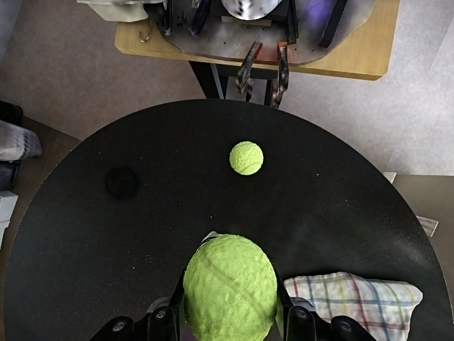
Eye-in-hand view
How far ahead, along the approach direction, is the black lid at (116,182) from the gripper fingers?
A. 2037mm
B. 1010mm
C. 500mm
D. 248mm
D.

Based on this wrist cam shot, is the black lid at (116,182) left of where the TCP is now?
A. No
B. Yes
B.

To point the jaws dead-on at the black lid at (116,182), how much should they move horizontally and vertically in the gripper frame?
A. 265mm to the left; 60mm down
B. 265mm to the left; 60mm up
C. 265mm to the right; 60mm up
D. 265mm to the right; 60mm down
B.

